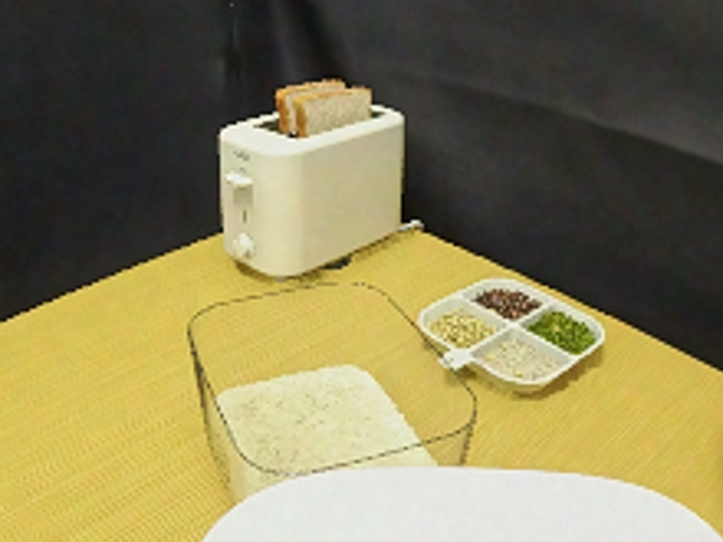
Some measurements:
What depth would a depth sensor at the camera report for the white toaster @ column 310, row 185?
A: 449 millimeters B: 805 millimeters
=> B
Okay, the spot at pixel column 129, row 172 versus the spot at pixel column 185, row 425: which one's closer to the camera?
A: the spot at pixel column 129, row 172 B: the spot at pixel column 185, row 425
=> B
Of the spot at pixel column 11, row 87 and the white divided dish @ column 507, row 333, which lies nearer to the camera?
A: the white divided dish @ column 507, row 333 B: the spot at pixel column 11, row 87
=> A
